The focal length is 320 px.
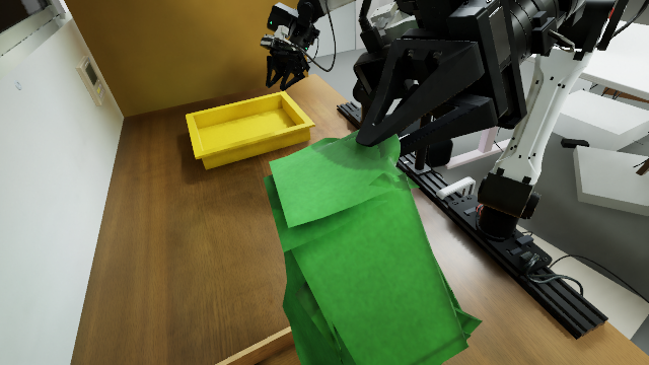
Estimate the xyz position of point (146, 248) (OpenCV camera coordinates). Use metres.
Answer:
(-0.387, 0.145, 0.706)

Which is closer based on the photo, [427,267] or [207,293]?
[427,267]

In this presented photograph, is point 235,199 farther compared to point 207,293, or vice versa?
point 235,199

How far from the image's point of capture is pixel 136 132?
114.2cm

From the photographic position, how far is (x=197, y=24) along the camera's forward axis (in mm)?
1161

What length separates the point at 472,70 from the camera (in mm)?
179

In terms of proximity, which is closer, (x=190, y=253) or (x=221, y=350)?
(x=221, y=350)

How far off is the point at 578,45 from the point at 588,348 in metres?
0.440

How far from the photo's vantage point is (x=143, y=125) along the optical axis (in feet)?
3.878

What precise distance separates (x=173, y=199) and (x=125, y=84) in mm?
632

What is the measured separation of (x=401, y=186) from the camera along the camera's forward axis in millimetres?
176

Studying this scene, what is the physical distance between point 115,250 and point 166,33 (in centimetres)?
80.7

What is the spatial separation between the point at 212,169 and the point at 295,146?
252mm

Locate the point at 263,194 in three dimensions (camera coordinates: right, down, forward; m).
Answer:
(-0.156, 0.030, 0.823)

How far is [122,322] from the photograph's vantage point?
1.877 feet

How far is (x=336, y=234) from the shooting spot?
0.173 m

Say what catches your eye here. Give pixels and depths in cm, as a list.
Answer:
- tub (246, 130): 108.5 cm

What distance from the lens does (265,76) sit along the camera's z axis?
4.476 feet
